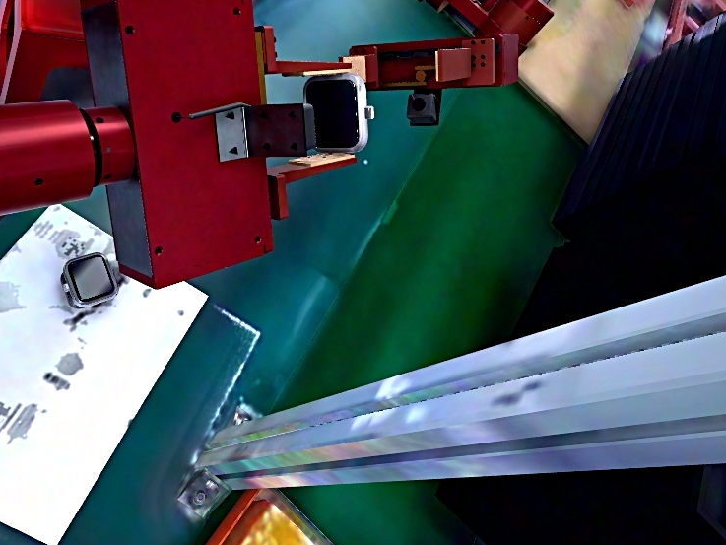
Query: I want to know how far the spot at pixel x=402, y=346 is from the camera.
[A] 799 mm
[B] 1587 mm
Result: [A]
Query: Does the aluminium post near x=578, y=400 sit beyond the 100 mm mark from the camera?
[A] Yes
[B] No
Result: [A]
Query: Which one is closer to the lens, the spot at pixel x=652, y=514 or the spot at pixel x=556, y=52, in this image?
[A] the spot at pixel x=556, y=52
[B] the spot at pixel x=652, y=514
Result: [B]
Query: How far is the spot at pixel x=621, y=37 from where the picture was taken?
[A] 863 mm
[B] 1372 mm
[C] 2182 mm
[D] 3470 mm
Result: [B]
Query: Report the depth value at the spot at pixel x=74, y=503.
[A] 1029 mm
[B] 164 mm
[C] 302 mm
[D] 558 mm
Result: [D]
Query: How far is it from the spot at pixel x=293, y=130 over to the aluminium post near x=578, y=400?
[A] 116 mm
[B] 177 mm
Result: [B]
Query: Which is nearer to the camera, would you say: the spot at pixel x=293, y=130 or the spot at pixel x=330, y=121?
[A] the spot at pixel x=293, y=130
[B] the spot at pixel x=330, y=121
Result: [A]
